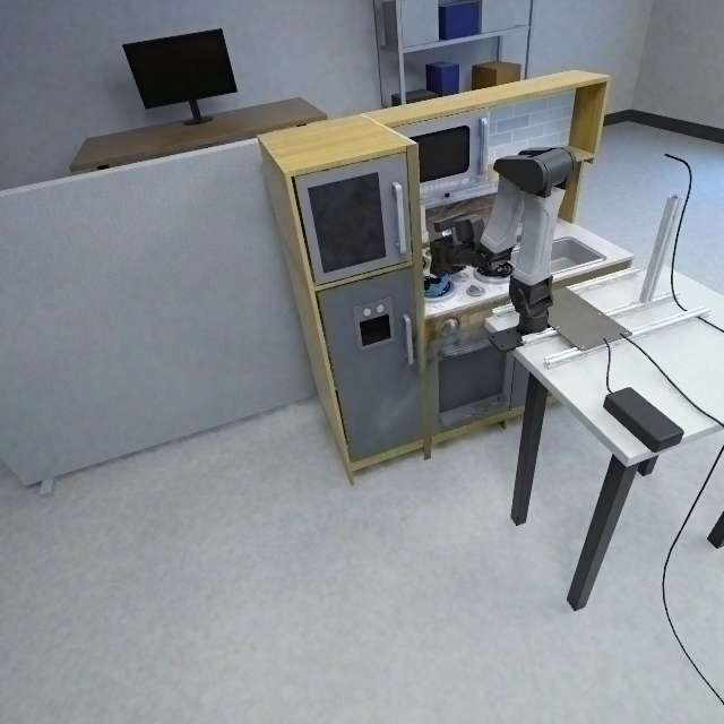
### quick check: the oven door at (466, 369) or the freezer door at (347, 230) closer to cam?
the freezer door

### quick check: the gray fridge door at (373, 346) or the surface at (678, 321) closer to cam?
the surface at (678, 321)

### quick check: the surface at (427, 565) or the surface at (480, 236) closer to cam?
the surface at (480, 236)

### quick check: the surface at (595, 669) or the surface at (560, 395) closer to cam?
the surface at (560, 395)

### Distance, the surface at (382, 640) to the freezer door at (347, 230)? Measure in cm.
104.7 cm

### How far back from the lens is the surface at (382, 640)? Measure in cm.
125.0 cm

